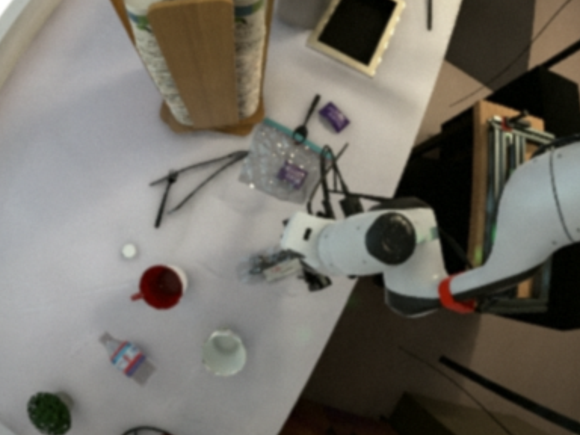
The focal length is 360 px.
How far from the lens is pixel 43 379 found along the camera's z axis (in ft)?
2.260

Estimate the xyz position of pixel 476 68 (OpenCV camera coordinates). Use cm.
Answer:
(112.9, -87.0, 182.2)

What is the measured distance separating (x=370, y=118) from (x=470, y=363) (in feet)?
5.297

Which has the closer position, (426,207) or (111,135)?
(426,207)

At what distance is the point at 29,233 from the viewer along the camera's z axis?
2.318 ft

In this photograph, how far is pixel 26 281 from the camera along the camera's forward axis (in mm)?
699

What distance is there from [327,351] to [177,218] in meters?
1.168

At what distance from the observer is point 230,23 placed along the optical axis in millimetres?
367

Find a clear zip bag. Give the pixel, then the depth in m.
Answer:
(284,172), 0.755 m

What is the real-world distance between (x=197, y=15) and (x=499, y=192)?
2.850 ft

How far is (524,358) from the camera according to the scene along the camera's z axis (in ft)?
5.808

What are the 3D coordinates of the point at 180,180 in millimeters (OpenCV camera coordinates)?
(-240, -77, 759)

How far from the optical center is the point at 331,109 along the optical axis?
0.791 m

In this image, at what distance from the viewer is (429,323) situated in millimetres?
1707

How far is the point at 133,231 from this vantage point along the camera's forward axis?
2.429ft

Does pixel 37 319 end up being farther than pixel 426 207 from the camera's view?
Yes

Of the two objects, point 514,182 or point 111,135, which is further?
point 111,135

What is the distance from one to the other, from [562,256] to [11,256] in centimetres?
155.9
